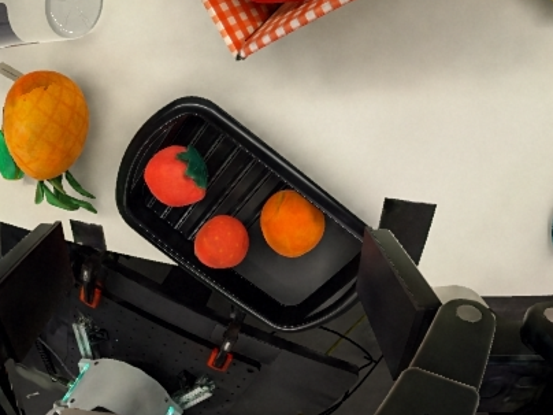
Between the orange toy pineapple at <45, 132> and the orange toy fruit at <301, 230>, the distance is 23 cm.
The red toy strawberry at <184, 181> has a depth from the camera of 29 cm.
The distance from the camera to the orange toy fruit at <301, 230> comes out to 30 cm.
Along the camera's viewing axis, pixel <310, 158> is 32 cm out.
